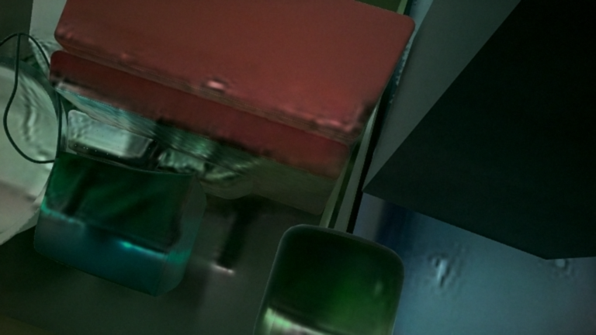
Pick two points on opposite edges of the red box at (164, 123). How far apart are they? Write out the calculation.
Real size ≈ 21.7 cm
Endpoints: (50, 85), (337, 181)
Size in pixels = √((337 - 50)² + (181 - 85)²) = 303 px
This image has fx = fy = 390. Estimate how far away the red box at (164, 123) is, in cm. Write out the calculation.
Distance = focal length · real size / size in pixels = 390 · 21.7 / 303 = 27.9 cm
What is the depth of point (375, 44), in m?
0.288
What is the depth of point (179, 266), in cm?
35.6
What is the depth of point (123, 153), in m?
0.336
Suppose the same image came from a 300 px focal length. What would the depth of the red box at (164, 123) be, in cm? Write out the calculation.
Distance = focal length · real size / size in pixels = 300 · 21.7 / 303 = 21.5 cm
